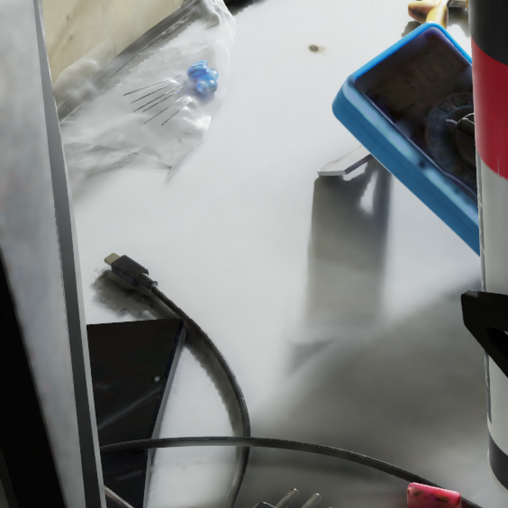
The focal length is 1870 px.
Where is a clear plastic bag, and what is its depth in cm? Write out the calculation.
Position in the image: (154, 64)
Endpoints: (88, 52), (220, 100)
Size in pixels = √((220 − 88)² + (100 − 52)²) = 140 px
Actual size ≈ 7.2 cm
Distance = focal length × actual size ÷ size in pixels = 1870 × 7.2 ÷ 140 = 96.2 cm
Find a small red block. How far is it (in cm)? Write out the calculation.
Position in the image: (417, 491)
Endpoints: (407, 494), (461, 506)
Size in pixels = √((461 − 407)² + (506 − 494)²) = 55 px
Actual size ≈ 2.3 cm
Distance = focal length × actual size ÷ size in pixels = 1870 × 2.3 ÷ 55 = 78.2 cm
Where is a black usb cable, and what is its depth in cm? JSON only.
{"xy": [140, 277], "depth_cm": 86.6}
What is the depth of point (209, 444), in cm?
78.2
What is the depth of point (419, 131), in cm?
85.7
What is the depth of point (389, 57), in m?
0.871
